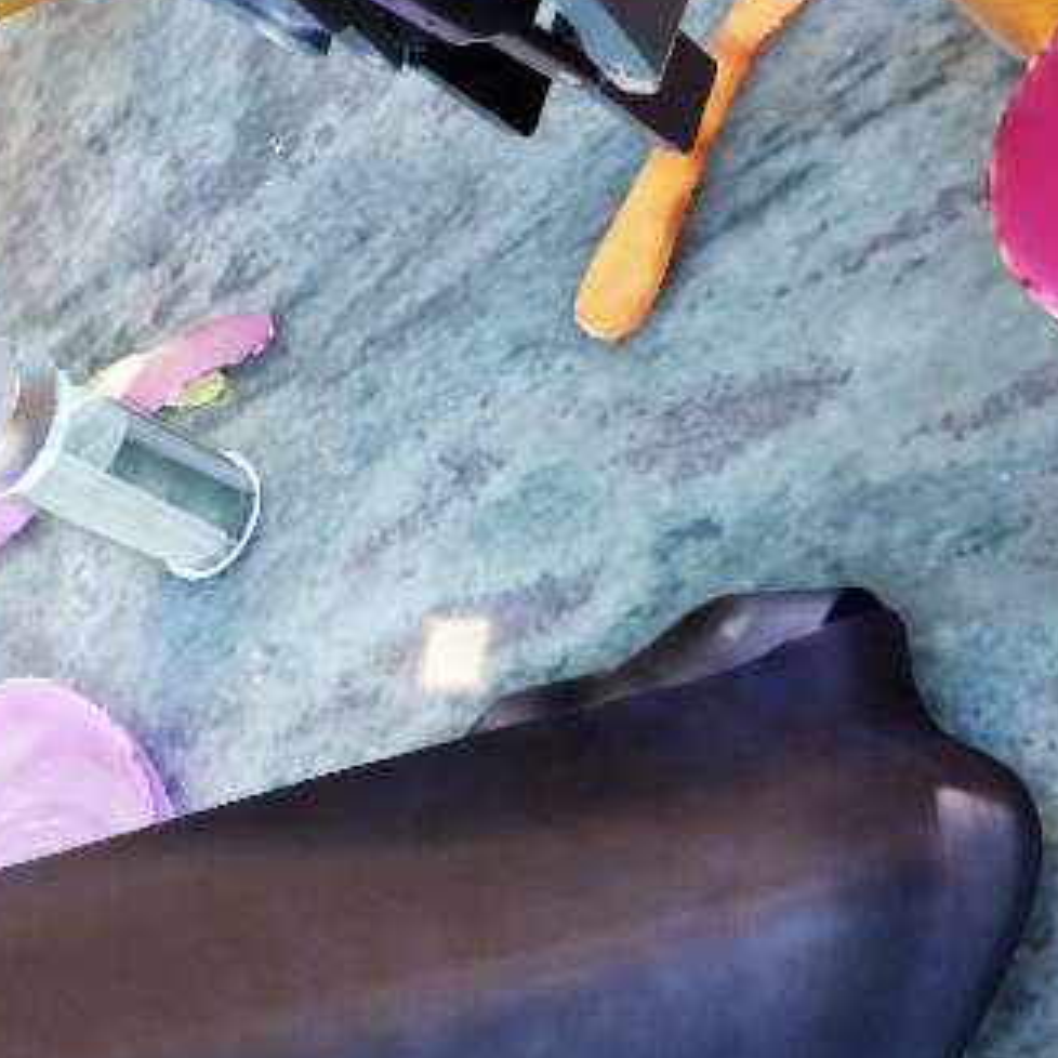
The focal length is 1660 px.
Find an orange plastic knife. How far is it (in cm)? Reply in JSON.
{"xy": [631, 293], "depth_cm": 45.2}
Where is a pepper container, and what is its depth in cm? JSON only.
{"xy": [199, 514], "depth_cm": 50.6}
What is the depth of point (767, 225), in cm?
44.1
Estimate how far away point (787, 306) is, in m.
0.429
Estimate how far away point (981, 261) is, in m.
0.399
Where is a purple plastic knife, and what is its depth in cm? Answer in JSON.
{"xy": [219, 335], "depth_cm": 55.4}
